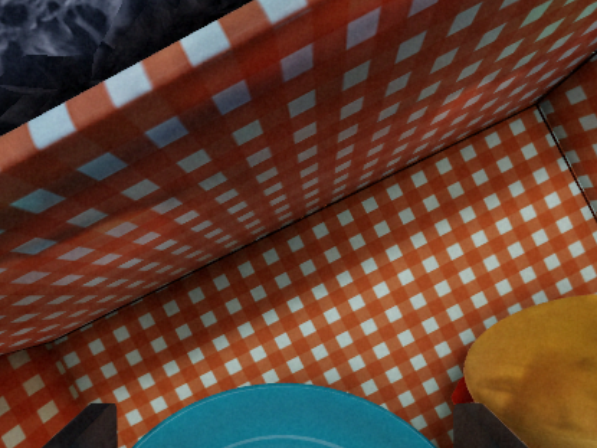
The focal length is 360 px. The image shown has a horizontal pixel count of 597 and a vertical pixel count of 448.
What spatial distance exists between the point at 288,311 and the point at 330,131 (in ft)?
0.269

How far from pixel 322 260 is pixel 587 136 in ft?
0.345

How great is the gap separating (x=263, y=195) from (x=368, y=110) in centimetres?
3.4

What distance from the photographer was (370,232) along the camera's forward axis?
0.139 metres

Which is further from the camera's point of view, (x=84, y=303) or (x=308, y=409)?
(x=84, y=303)

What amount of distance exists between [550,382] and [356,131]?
87 mm

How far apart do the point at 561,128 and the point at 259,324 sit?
5.41 inches

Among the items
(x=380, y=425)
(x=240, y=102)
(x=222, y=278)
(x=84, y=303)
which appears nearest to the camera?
(x=240, y=102)

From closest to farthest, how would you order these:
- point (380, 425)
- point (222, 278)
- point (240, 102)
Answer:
point (240, 102)
point (380, 425)
point (222, 278)

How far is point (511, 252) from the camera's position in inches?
5.55

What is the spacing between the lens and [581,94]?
0.414ft

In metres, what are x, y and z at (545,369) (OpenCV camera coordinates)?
(0.071, 0.042, 0.105)

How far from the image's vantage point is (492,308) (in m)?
0.141

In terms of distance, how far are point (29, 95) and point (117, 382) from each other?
4.16 inches

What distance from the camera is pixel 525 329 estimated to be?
12.4cm

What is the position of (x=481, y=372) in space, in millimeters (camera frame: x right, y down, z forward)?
(58, 47, 114)

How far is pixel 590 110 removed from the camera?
126 mm

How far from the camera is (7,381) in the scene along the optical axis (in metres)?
0.117

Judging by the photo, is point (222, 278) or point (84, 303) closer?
point (84, 303)

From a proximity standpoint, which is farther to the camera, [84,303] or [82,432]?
[84,303]

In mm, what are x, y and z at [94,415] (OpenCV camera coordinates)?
(-46, 43, 80)

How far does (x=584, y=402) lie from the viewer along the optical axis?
8.9cm

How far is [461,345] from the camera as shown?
141mm
